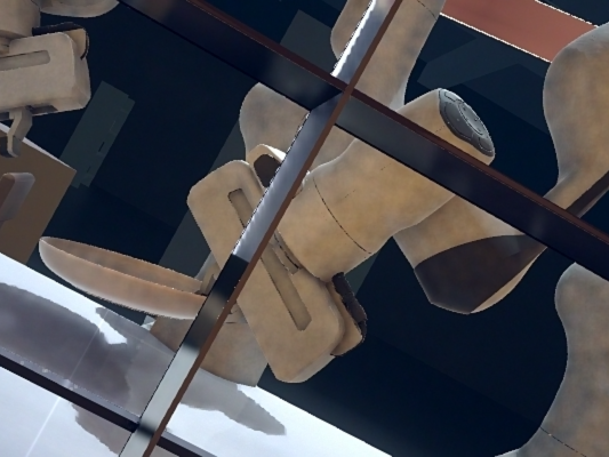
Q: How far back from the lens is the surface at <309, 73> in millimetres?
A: 385 mm
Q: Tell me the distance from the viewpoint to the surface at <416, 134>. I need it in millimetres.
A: 388 mm
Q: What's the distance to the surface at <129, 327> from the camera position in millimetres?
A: 1029 mm
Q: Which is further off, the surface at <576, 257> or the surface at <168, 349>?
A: the surface at <168, 349>
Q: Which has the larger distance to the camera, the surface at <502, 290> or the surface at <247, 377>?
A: the surface at <247, 377>
